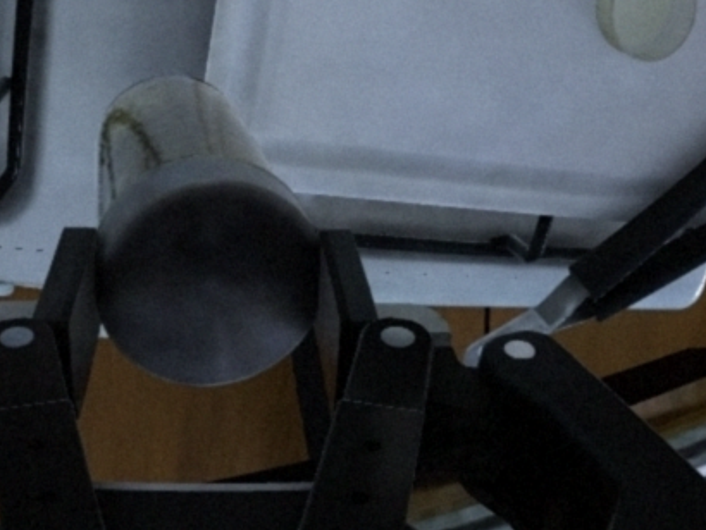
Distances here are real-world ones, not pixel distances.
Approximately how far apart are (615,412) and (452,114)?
21.2cm

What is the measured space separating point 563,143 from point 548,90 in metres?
0.024

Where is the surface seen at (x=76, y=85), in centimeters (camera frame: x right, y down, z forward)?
(-10.6, -6.9, 31.2)

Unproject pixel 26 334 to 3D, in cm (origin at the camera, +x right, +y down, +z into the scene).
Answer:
(-4.9, 1.1, 12.3)

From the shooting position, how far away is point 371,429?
4.21 inches

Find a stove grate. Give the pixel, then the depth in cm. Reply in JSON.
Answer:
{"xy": [24, 11], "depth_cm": 29.3}

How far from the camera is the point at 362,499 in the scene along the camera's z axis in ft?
0.315

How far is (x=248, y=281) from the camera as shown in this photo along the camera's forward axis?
0.161m

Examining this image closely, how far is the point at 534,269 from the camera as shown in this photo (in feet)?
1.345

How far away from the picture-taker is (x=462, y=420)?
129 millimetres

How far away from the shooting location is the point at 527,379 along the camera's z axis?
12.3cm

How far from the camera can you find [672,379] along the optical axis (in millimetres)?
672

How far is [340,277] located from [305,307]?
18mm

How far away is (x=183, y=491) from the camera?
10.2 cm

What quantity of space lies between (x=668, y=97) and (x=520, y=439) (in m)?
0.254
